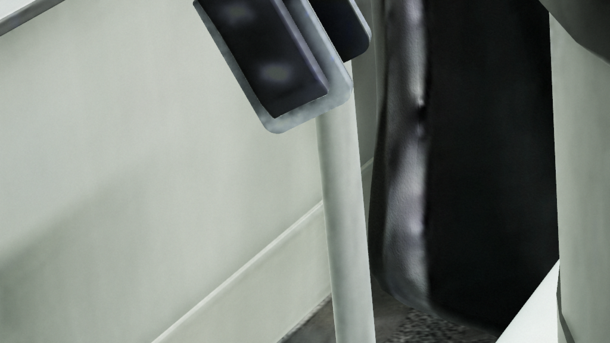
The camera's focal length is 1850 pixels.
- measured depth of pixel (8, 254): 1.53 meters
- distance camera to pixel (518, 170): 1.72 meters
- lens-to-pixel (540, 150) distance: 1.73 meters
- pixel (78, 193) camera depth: 1.60 meters
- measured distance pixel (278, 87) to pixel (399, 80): 1.34 meters
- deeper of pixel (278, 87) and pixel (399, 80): pixel (399, 80)
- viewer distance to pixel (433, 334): 1.92 meters
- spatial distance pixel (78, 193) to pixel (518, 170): 0.41 meters
